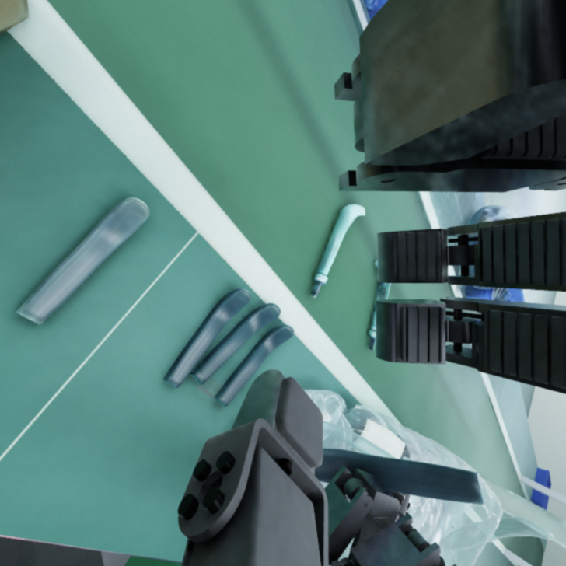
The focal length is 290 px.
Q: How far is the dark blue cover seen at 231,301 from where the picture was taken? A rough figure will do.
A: About 33 centimeters
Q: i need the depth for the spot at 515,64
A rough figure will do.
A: About 3 centimeters
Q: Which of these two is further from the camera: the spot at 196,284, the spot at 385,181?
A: The spot at 196,284
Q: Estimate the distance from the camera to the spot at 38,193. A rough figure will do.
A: About 21 centimeters
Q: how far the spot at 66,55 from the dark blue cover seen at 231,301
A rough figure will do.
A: About 26 centimeters
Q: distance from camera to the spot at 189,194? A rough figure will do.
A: About 29 centimeters
